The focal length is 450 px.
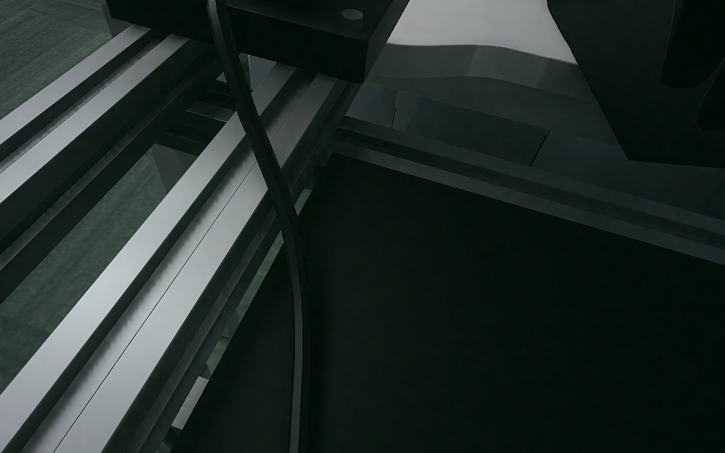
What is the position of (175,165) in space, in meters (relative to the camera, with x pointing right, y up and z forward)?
(-0.229, 0.075, 0.554)

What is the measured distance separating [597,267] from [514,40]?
20.1 cm

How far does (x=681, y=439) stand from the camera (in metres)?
0.138

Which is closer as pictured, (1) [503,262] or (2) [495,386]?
(2) [495,386]

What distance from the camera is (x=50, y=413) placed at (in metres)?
0.108

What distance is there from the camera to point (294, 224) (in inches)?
5.87

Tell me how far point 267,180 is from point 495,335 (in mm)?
93

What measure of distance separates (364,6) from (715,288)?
0.184 meters

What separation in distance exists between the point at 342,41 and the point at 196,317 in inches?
4.80

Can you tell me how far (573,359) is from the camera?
15.1 cm

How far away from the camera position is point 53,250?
1.030 m

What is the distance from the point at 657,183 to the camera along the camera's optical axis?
1.105 m

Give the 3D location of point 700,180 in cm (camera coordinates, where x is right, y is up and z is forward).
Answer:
(79.4, 10.9, 106.0)

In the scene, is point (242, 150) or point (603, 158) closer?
point (242, 150)

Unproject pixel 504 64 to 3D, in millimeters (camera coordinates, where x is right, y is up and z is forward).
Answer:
(100, 114, 318)

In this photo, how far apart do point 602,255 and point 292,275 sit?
0.124m

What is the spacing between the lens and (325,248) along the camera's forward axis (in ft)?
0.557

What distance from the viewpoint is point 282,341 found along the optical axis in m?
0.145

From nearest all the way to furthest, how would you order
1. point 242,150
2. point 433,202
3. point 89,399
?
1. point 89,399
2. point 242,150
3. point 433,202

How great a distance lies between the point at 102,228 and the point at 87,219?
48 millimetres

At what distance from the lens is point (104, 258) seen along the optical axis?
1031 mm

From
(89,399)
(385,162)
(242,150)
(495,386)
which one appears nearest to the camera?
(89,399)
